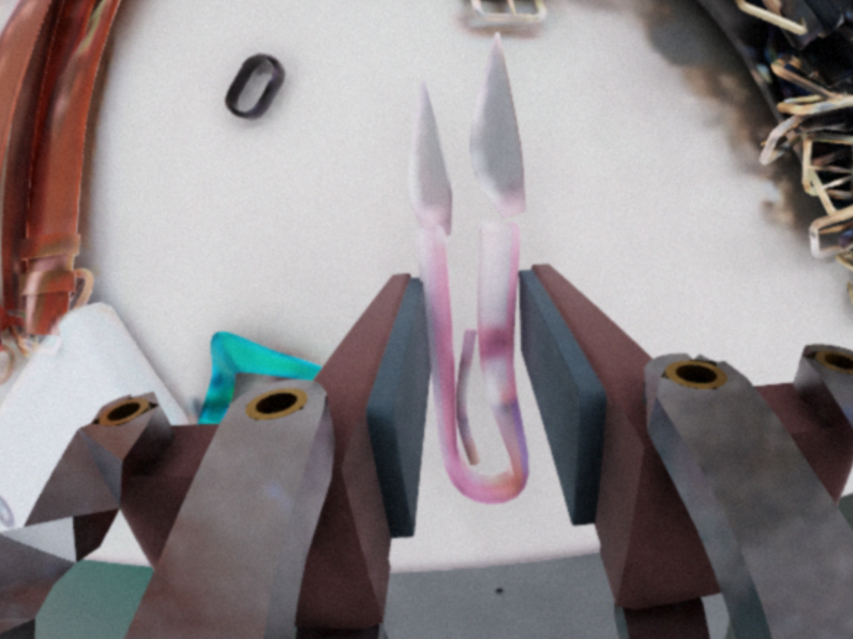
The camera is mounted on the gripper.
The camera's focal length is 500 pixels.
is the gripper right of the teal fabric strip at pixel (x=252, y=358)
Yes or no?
yes
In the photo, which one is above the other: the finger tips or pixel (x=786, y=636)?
the finger tips
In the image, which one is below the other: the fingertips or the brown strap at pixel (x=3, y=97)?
the fingertips
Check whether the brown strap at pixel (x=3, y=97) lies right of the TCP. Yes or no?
no
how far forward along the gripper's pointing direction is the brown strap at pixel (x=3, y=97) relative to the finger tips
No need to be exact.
~4 centimeters
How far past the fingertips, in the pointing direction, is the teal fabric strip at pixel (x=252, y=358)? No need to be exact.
~4 centimeters
